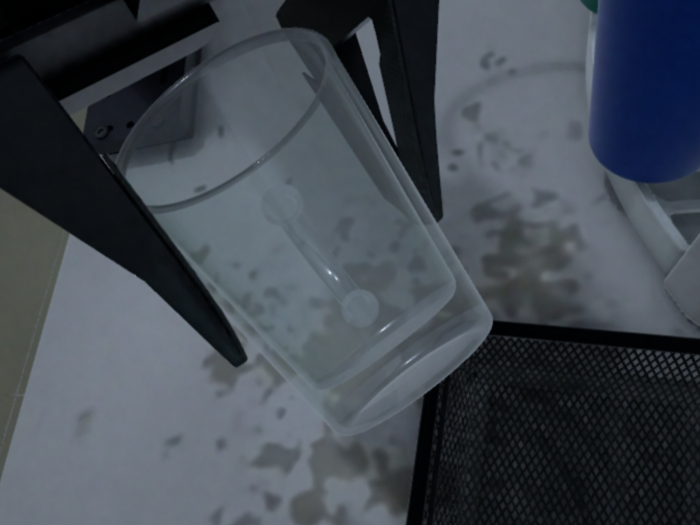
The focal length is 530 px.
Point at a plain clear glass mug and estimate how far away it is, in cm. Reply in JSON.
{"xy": [314, 221], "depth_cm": 11.8}
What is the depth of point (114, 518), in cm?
26.9
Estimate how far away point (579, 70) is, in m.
0.296
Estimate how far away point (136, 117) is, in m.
0.333
